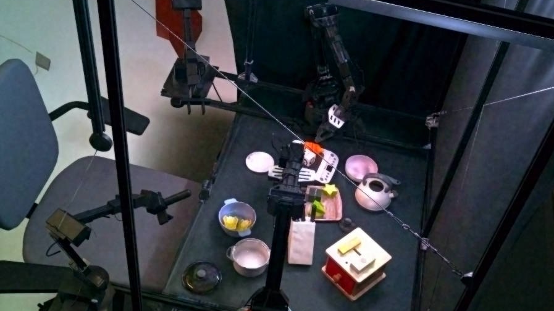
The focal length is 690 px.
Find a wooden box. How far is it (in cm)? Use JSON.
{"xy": [357, 287], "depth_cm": 209.8}
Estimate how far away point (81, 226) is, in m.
1.71
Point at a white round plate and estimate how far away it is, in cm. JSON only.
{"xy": [256, 158], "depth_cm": 246.4}
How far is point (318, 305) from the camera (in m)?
2.11
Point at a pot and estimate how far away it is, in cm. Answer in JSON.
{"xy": [253, 261], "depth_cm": 217.7}
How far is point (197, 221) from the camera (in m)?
2.25
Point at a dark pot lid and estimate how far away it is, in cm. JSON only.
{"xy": [194, 274], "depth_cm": 210.4}
